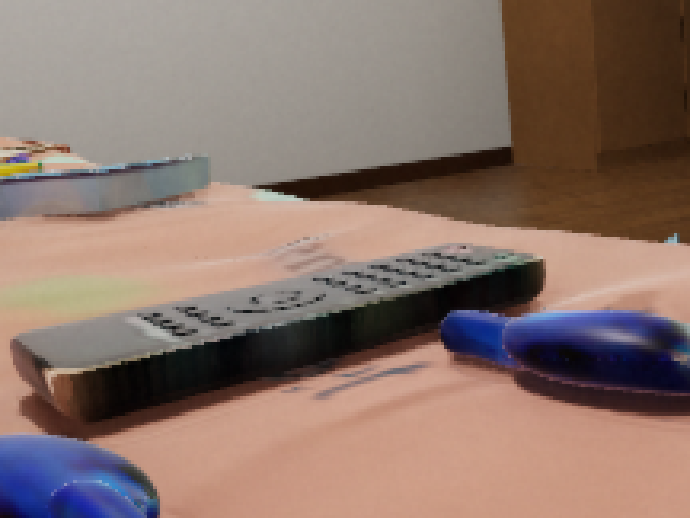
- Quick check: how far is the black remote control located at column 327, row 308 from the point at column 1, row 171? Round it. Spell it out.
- Ninety centimetres
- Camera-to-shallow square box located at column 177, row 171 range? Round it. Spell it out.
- Seventy-eight centimetres
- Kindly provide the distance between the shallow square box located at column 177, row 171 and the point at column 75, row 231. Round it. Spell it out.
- Sixteen centimetres
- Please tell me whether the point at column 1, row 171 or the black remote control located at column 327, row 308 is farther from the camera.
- The point at column 1, row 171
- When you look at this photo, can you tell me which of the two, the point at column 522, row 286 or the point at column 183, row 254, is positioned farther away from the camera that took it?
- The point at column 183, row 254
